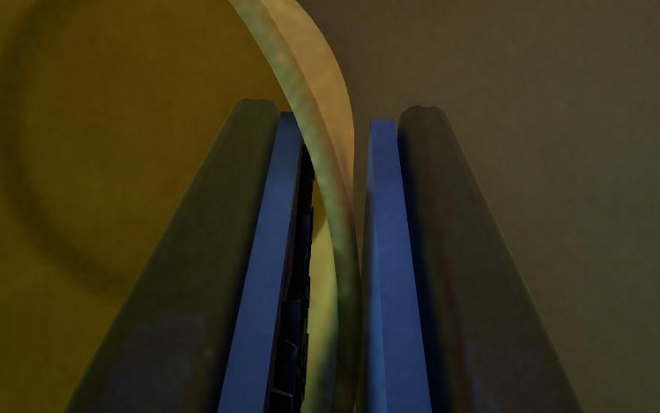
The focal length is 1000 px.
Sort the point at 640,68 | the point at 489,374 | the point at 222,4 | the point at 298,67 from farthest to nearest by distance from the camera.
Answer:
the point at 640,68, the point at 222,4, the point at 298,67, the point at 489,374

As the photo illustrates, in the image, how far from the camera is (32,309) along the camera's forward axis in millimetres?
142

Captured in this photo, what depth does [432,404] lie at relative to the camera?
0.048 meters

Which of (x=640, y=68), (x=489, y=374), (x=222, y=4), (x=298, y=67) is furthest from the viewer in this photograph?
(x=640, y=68)

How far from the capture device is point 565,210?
0.570ft

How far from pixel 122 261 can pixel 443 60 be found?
6.4cm

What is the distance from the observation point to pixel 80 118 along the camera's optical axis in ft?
0.491

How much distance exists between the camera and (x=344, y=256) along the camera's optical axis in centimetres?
6.7

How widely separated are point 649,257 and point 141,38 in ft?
0.304

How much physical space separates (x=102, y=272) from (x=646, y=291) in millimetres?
92

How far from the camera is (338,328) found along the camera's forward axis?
0.069m

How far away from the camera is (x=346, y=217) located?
0.067 meters

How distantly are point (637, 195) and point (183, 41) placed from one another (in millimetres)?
81

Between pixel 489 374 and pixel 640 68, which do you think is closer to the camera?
pixel 489 374

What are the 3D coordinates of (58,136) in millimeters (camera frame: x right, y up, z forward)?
(-41, 10, 151)

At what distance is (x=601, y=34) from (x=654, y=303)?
47 mm

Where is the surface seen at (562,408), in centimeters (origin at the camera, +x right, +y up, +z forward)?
(1.0, -0.9, 4.3)

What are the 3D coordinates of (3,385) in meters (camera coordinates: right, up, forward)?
(-0.041, -0.022, 0.126)

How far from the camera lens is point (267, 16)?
6.5 centimetres

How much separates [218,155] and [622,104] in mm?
114

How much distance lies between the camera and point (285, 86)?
0.215 feet

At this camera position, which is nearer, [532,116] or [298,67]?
[298,67]
